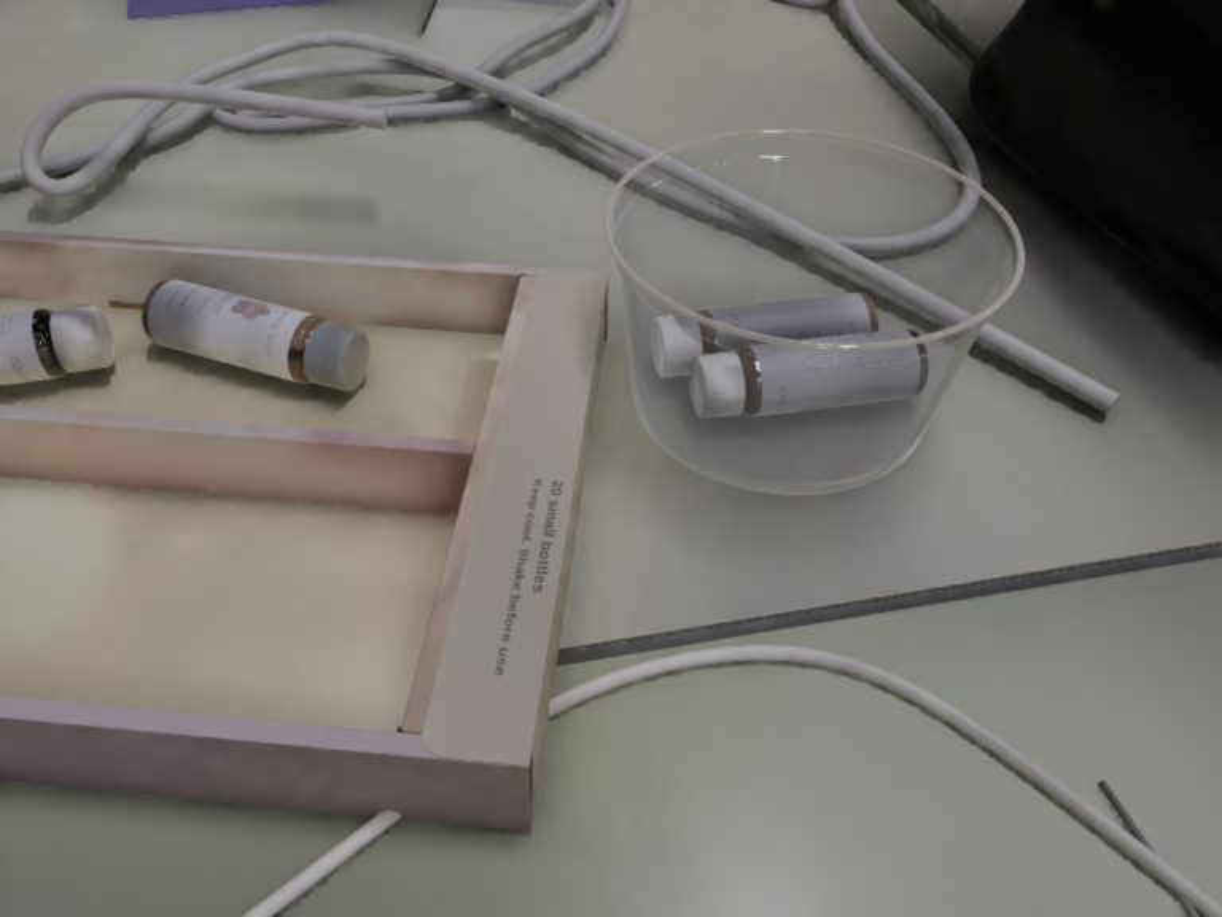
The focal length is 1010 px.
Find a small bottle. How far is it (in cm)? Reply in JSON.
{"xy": [34, 343], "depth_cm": 33.3}
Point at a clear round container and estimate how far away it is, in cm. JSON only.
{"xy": [716, 384], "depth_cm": 28.9}
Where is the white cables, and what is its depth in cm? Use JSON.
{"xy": [298, 109], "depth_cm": 40.1}
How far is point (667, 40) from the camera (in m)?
0.569
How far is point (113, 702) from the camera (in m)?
0.263
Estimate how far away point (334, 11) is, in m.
0.589
